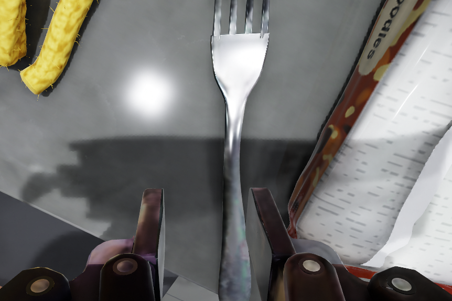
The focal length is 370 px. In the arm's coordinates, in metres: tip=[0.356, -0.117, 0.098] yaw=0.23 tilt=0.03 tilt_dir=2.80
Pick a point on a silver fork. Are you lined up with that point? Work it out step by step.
Silver fork: pixel (243, 59)
Going straight down, the gripper lands at: (203, 153)
Gap right in the picture ≈ 0.017 m
Gap up in the picture ≈ 0.046 m
Picture right, in the arm's axes = (cos(yaw), sin(yaw)) = (cos(0.23), sin(0.23)) = (0.974, 0.228)
Picture up, in the arm's axes = (-sin(yaw), cos(yaw)) = (-0.228, 0.974)
Move = gap right × picture right + gap up × picture up = 0.017 × (0.974, 0.228) + 0.046 × (-0.228, 0.974) = (0.006, 0.049) m
Goal = tip + move = (0.356, -0.117) + (0.006, 0.049) = (0.362, -0.068) m
Distance to move = √(0.006² + 0.049²) = 0.049 m
Lined up (within 0.02 m)? 0.049 ≥ 0.02, so no
